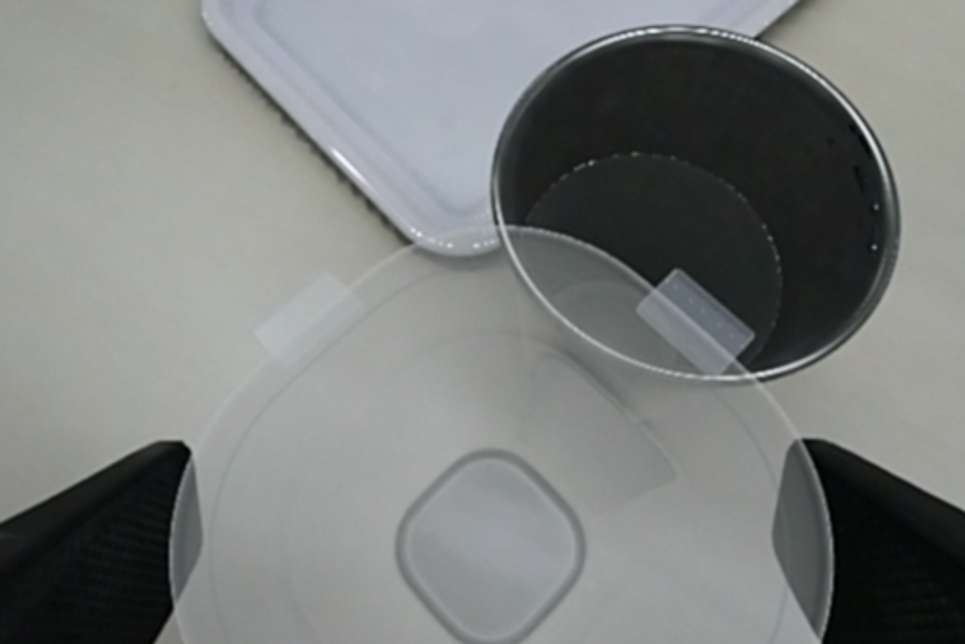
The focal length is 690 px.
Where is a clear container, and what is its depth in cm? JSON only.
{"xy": [415, 585], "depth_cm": 23.4}
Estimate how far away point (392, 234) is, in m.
0.28
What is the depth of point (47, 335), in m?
0.27
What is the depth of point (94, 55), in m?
0.32
